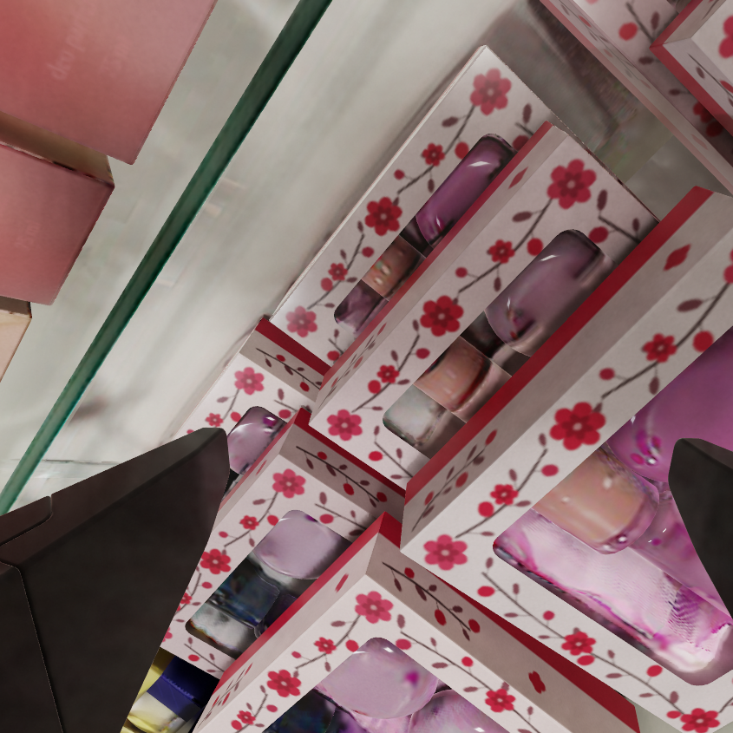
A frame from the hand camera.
In this wrist-cam shot, is pixel [7, 175] on the left or the right side of the fingers?
left
Does pixel [356, 552] lie on the left-hand or right-hand side of the gripper?
left
Compute the lateral displacement of pixel [422, 607] from the center of the fingertips. (in millimeters)
left by 3 mm
how far forward must the claw go to be level with pixel [356, 552]
(in millimeters)
126 mm
In the approach direction, what's the distance between the fingertips and pixel [422, 607], in millimeters?
97 mm
